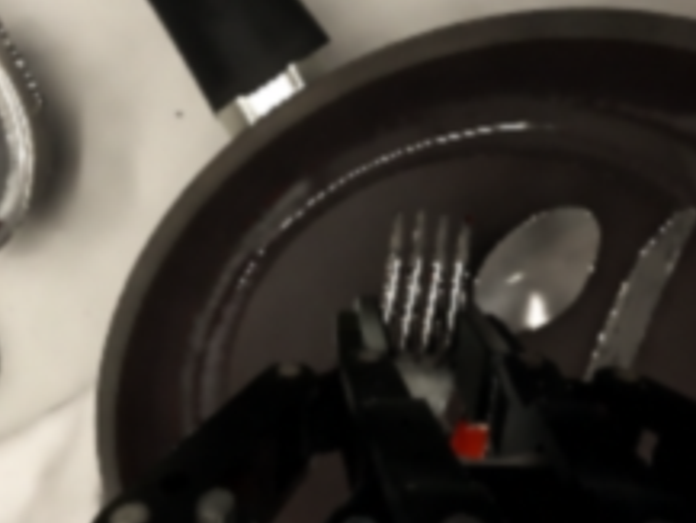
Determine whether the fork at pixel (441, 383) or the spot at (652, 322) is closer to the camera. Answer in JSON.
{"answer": "fork at pixel (441, 383)"}
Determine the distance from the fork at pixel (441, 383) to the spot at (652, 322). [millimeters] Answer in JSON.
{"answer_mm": 135}
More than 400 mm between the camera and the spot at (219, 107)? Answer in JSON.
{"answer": false}
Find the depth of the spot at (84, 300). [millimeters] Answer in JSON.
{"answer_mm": 236}
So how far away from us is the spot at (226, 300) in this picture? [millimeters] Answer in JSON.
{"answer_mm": 232}
